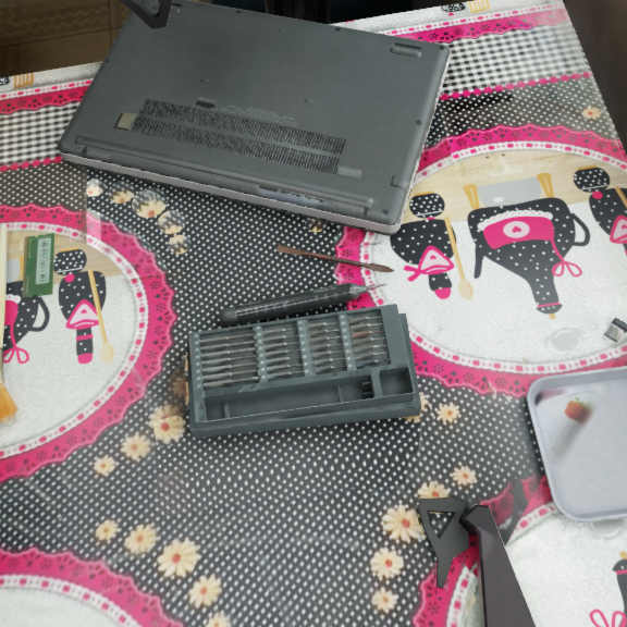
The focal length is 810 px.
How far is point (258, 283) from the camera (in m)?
0.76
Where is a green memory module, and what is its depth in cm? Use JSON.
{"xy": [39, 254], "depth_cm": 79.8}
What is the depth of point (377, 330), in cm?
68.6
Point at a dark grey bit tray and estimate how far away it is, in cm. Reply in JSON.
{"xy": [302, 381], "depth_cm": 66.6}
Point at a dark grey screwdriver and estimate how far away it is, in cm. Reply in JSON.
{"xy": [345, 292], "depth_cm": 73.2}
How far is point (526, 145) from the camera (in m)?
0.81
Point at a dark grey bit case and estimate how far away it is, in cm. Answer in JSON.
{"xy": [297, 422], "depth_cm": 68.2}
